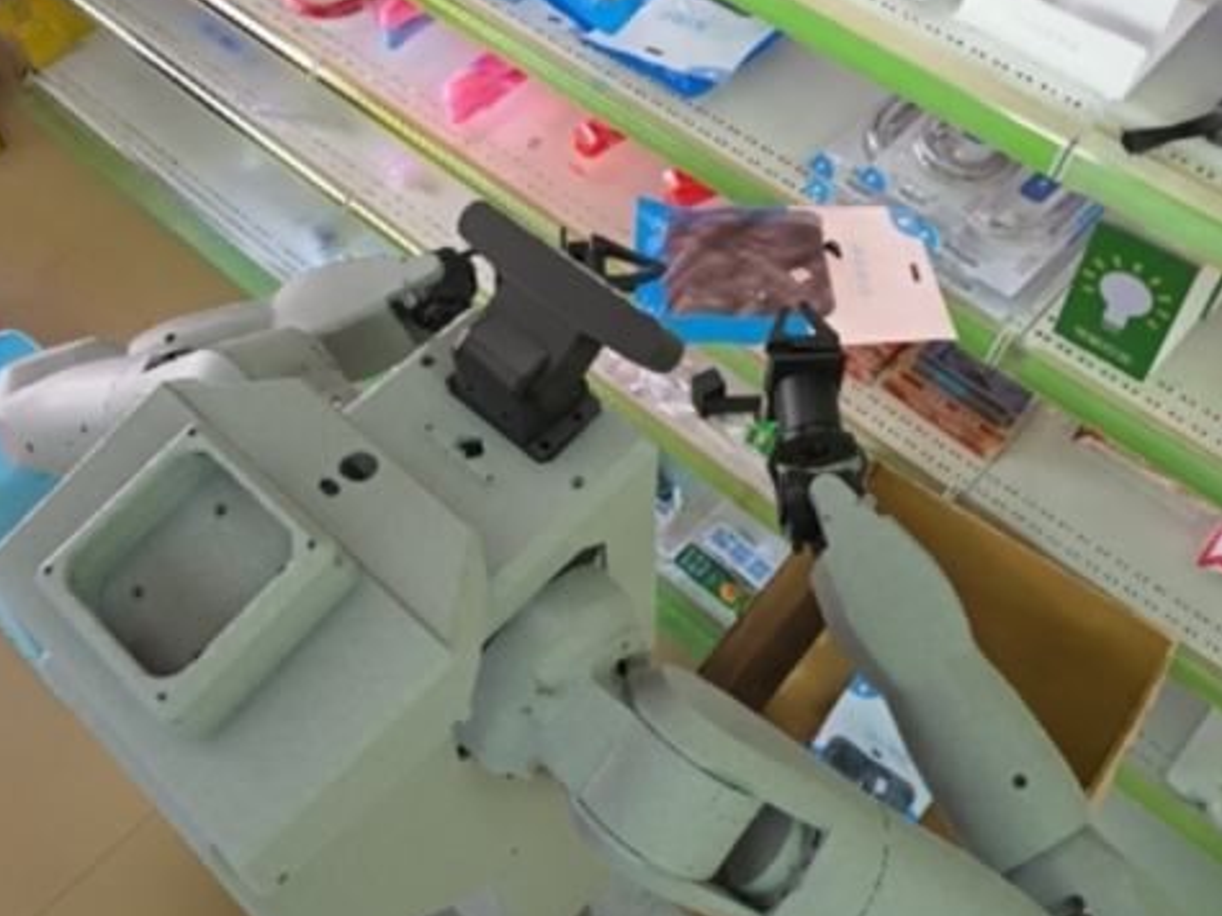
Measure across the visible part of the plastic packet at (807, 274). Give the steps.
Actual size ≈ 26.4 cm
Edge pixels: (666, 270), (935, 278)
Size in pixels = sqrt((935 - 666)^2 + (278 - 270)^2) = 269 px
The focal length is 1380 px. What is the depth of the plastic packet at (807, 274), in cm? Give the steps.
Depth = focal length * actual size / size in pixels = 1380 * 26.4 / 269 = 135.4 cm
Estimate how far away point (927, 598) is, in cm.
111.5
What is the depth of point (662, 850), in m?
0.861
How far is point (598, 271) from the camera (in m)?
1.327
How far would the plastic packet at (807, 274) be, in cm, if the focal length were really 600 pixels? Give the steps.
Depth = focal length * actual size / size in pixels = 600 * 26.4 / 269 = 58.9 cm
